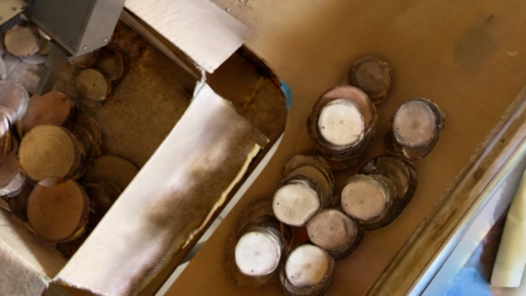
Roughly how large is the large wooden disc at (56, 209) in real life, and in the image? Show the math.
Actual size ≈ 6.8 cm
Endpoints: (51, 241), (62, 177)
Size in the image = sqrt((62 - 51)^2 + (241 - 177)^2) = 65 px
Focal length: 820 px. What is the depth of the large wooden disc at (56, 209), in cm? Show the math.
Depth = focal length * actual size / size in the image = 820 * 6.8 / 65 = 85.8 cm
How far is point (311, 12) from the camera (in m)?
0.902
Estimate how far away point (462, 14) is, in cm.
89.9
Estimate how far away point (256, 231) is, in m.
0.777
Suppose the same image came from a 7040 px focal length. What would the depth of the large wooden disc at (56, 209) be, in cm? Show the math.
Depth = focal length * actual size / size in the image = 7040 * 6.8 / 65 = 736.5 cm
